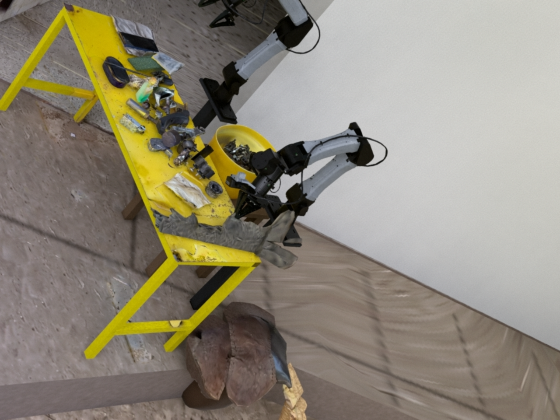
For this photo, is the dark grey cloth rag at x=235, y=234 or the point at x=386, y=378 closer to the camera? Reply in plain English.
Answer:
The dark grey cloth rag at x=235, y=234 is closer to the camera.
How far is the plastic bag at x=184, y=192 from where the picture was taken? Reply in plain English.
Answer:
Somewhere near 8.3 feet.
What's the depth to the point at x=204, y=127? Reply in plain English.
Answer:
I'd say 10.3 feet.
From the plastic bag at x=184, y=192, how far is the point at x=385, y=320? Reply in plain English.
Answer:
Estimated: 5.4 feet.
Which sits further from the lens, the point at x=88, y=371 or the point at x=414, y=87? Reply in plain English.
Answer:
My answer is the point at x=414, y=87.
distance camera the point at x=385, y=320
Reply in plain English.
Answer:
12.6 feet, roughly.
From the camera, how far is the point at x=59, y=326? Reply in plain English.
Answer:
I'd estimate 8.5 feet.
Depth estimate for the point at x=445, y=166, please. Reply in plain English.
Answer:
Maybe 12.3 feet.
